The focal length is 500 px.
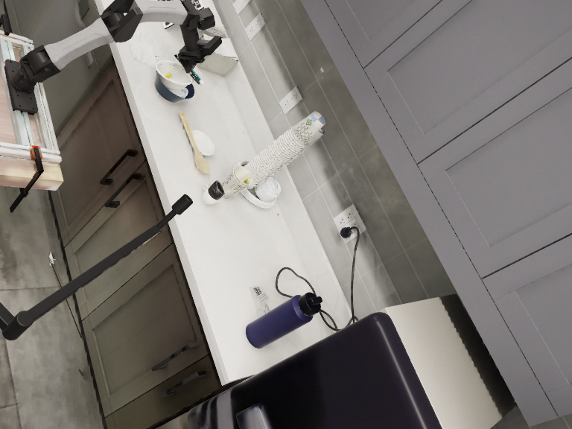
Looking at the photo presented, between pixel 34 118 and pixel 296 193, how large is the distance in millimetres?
1016

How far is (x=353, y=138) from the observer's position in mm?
1972

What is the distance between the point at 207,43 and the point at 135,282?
90.2 cm

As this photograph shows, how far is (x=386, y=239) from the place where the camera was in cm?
186.1

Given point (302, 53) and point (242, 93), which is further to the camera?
point (242, 93)

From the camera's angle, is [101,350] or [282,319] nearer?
[282,319]

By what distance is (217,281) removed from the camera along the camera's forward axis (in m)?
1.671

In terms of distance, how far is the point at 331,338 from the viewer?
1265mm

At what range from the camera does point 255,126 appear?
2286 mm

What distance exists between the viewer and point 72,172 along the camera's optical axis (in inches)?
86.44

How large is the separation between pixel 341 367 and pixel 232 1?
191.1 cm

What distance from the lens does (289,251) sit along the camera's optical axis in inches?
80.57

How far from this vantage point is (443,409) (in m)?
1.176

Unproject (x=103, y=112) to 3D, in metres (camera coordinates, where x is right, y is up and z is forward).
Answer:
(-0.748, 0.416, 2.057)

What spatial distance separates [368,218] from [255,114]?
2.464 ft

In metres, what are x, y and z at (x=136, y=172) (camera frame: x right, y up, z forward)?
(-0.557, 0.157, 1.875)

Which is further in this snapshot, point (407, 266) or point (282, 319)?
point (407, 266)

